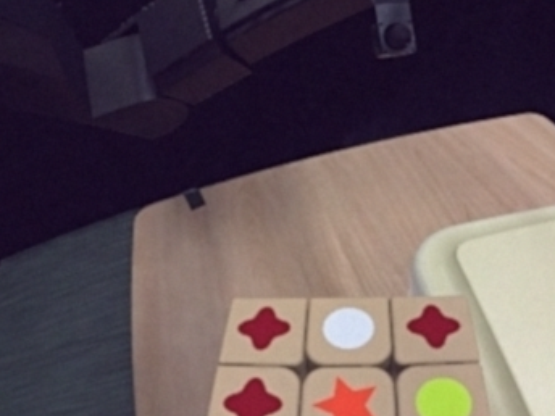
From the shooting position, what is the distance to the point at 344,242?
1.363 feet

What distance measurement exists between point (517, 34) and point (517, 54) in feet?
0.274

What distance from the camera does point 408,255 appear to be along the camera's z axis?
387mm

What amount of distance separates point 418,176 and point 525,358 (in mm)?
359

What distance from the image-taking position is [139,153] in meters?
1.527

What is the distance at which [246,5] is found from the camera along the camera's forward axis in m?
0.360

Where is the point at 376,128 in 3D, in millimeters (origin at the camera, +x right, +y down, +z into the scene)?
(386, -324, 1649)

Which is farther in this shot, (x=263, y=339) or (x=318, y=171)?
(x=318, y=171)

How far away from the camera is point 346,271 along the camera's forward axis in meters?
0.386

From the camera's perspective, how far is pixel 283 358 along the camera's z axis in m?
0.085

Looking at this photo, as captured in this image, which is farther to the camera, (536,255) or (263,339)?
(536,255)

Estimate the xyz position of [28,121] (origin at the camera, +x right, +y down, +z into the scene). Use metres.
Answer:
(-0.883, -0.327, 1.325)

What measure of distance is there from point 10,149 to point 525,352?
1.671 metres

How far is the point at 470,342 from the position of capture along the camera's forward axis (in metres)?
0.080

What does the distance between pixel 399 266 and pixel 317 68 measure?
4.030 ft

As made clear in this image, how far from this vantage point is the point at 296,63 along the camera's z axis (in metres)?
1.458

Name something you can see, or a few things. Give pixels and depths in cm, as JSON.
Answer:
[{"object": "wooden puzzle cube", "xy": [305, 389], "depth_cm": 7.9}]

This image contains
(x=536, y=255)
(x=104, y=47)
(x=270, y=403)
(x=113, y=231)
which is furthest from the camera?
(x=113, y=231)
